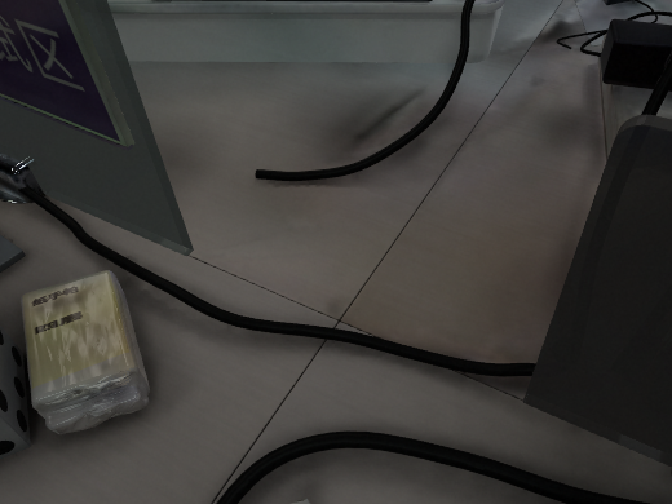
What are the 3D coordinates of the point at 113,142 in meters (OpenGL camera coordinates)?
(-0.110, 0.054, -0.298)

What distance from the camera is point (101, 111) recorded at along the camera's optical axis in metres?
0.284

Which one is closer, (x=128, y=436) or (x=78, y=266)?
(x=128, y=436)

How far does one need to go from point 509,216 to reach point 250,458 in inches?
8.29

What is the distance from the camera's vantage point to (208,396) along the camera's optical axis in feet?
0.957

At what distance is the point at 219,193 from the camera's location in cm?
39.5

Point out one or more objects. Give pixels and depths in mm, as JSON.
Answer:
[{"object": "black cable", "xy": [443, 362], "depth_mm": 286}]

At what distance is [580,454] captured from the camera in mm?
258

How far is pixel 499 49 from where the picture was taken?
0.505 metres

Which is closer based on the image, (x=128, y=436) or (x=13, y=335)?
(x=128, y=436)

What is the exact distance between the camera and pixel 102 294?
309 mm

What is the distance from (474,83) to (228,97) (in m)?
0.199

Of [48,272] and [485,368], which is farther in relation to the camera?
[48,272]

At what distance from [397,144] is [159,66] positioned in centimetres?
24.3

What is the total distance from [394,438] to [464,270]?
0.118 metres

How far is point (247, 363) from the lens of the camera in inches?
11.92

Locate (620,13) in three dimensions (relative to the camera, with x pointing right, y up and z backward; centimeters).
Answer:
(27.1, 22.7, -53.8)

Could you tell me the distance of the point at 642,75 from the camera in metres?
0.385
